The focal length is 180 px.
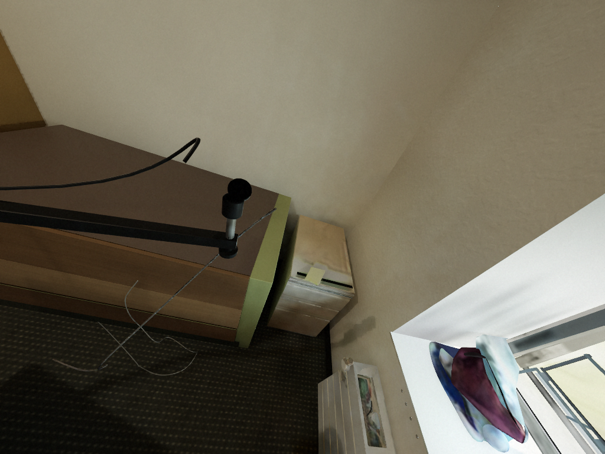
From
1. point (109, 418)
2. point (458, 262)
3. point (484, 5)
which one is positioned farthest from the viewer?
point (109, 418)

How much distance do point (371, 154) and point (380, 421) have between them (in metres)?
1.298

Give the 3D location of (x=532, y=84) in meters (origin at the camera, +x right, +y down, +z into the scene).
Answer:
(0.711, -0.442, 0.553)

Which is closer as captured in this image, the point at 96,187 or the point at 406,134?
the point at 96,187

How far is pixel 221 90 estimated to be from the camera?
0.976 metres

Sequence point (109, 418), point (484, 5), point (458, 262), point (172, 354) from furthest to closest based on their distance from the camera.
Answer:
point (172, 354), point (109, 418), point (484, 5), point (458, 262)

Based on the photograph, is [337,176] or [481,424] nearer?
[481,424]

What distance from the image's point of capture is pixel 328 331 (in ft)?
4.552

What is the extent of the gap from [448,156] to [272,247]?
35.27 inches

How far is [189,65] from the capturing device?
921 millimetres

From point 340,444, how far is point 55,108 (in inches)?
91.66

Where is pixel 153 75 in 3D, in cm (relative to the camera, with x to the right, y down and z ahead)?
(-79.7, -81.0, 95.3)

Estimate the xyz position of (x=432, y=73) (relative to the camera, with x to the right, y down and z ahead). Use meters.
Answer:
(0.648, -0.766, 0.887)

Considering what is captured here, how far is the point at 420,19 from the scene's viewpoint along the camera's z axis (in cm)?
78.4

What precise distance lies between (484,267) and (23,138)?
210.4cm

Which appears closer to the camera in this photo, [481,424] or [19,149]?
[481,424]

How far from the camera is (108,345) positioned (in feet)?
3.327

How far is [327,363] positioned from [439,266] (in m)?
1.066

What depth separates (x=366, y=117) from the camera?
1.015 m

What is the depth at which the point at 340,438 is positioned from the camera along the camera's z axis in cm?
74.7

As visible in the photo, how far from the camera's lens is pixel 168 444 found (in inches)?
32.64

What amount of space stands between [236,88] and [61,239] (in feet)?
3.272

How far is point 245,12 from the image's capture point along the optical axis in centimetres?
79.9
